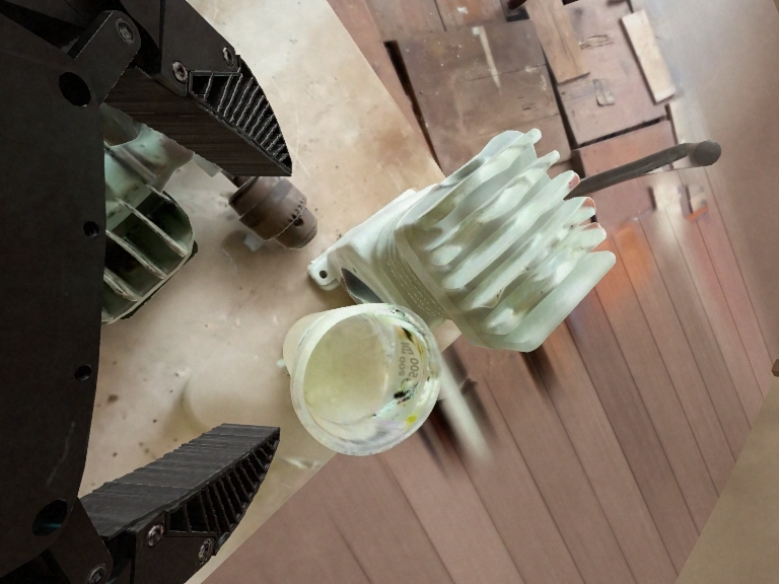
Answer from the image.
side-to-side offset of the surface at <586, 260> from fingertips
15.9 cm right
Before approaching the surface at <148, 145>, how far must I move horizontally and vertically to be lined up?
10.1 cm left / 9.2 cm up
The surface at <395, 350> sideways from the fingers: how far?
3.1 cm right
How far past the fingertips, in the pointing direction, is the pale yellow plastic cup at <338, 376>?
Roughly 9.0 cm
Does the TCP fall short of the surface at <586, 260> after 8 cm along its heading? Write 1 for yes and 0 for no.
0
